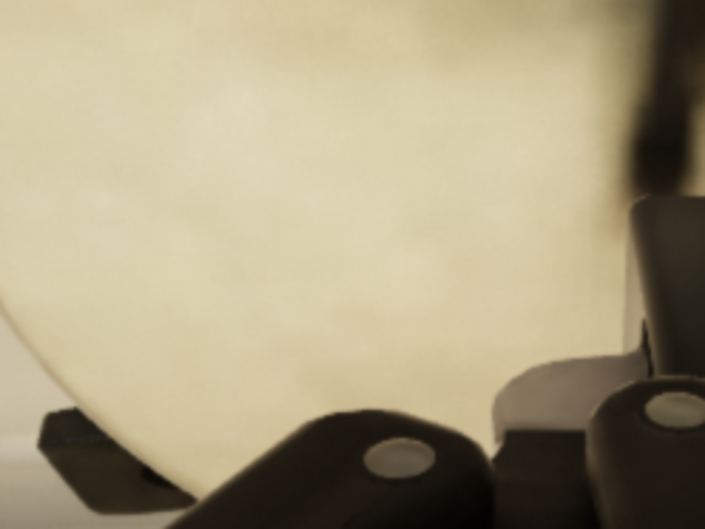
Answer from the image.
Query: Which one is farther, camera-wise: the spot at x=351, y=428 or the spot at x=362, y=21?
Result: spot at x=362, y=21
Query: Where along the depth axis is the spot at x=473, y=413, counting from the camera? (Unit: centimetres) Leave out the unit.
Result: 19
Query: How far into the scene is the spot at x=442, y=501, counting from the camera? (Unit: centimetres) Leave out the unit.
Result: 12
